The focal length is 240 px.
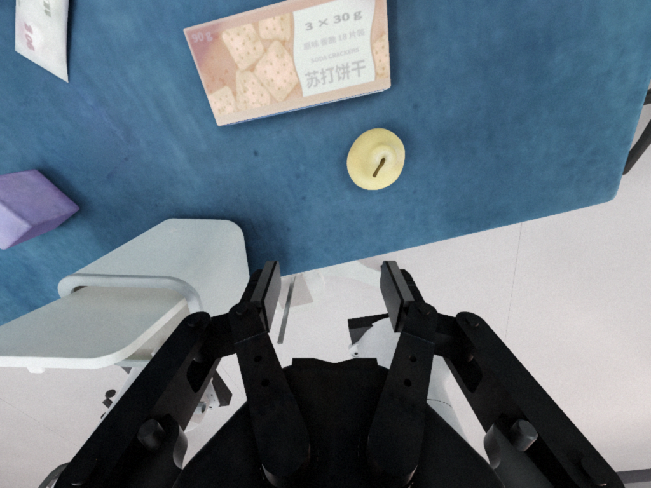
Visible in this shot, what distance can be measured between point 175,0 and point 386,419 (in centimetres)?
40.3

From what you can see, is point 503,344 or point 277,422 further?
point 503,344

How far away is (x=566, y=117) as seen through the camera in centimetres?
30.5

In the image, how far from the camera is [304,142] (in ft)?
1.051

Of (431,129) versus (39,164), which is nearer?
(431,129)

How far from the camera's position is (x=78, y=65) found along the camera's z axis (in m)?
0.281

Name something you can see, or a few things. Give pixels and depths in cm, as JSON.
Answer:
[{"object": "white toothpaste tube", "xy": [32, 42], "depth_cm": 26.7}, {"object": "yellow pear", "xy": [365, 166], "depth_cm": 26.2}]

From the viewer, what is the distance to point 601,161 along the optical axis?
1.083 ft

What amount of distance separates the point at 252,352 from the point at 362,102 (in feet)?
1.029

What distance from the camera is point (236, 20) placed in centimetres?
23.2

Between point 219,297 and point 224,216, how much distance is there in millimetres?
138

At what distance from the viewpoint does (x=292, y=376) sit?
80 millimetres

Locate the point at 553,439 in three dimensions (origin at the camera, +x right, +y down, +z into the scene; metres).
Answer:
(0.062, 0.053, 0.064)

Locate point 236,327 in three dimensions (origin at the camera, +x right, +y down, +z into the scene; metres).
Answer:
(-0.036, 0.034, 0.097)

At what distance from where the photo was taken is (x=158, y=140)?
32.0cm

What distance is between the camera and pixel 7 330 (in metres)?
0.181

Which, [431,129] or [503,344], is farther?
[431,129]

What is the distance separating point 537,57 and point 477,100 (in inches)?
2.78
